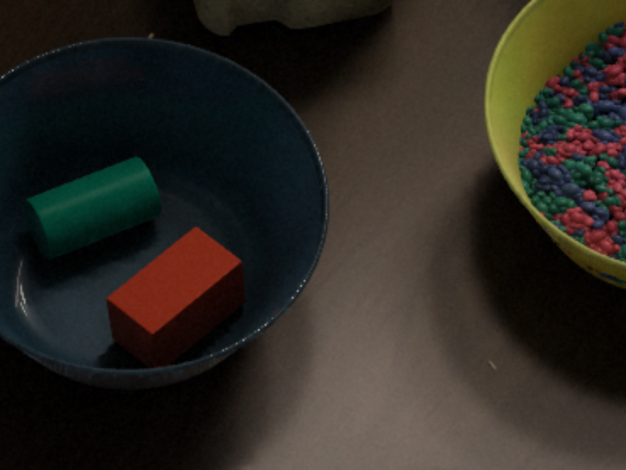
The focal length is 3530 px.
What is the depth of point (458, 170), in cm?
164.5
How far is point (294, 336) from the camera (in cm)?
159.6
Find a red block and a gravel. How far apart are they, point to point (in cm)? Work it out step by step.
Red block: pixel (192, 294), depth ~ 155.9 cm
Gravel: pixel (611, 141), depth ~ 162.2 cm
Difference across the image ~ 20.2 cm
Depth difference = 162.2 - 155.9 = 6.3 cm
Straight-line distance = sqrt(difference across the image**2 + depth difference**2) = sqrt(20.2**2 + 6.3**2) = 21.2 cm
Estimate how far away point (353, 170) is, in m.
1.641
